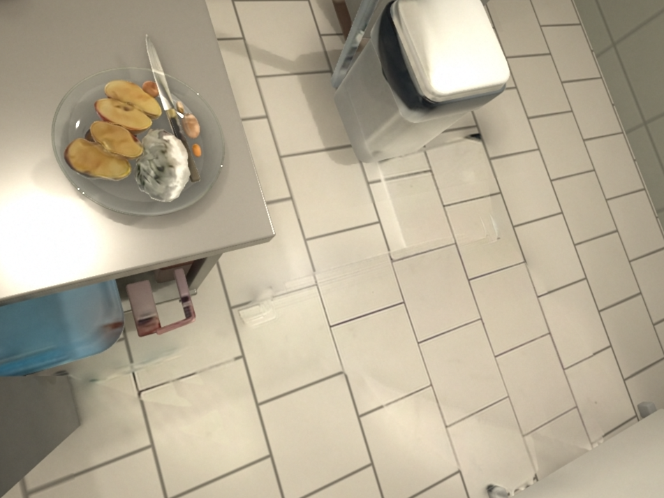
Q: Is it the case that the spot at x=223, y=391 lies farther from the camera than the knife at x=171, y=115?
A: Yes
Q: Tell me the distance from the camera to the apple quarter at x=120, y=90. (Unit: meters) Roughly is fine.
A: The picture puts the apple quarter at x=120, y=90 at a depth of 0.6 m.
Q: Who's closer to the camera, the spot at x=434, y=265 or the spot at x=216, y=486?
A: In this photo, of the spot at x=434, y=265 and the spot at x=216, y=486, the one closer to the camera is the spot at x=216, y=486.
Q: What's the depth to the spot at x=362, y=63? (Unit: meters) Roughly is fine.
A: From where the picture was taken, the spot at x=362, y=63 is about 1.7 m away.
